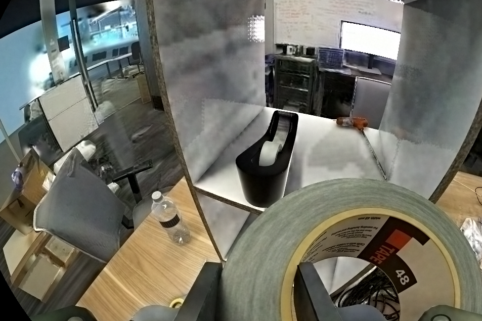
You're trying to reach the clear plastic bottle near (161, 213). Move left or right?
For the clear plastic bottle near (161, 213), it's left.
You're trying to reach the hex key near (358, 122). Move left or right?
For the hex key near (358, 122), it's right.
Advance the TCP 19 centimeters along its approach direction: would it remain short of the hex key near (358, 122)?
yes
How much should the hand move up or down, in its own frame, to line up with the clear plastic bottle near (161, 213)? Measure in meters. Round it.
Move the gripper 0.08 meters down.
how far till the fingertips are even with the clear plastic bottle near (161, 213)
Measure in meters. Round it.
The clear plastic bottle near (161, 213): 0.35 meters.
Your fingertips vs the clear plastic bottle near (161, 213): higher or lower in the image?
The fingertips are lower in the image.
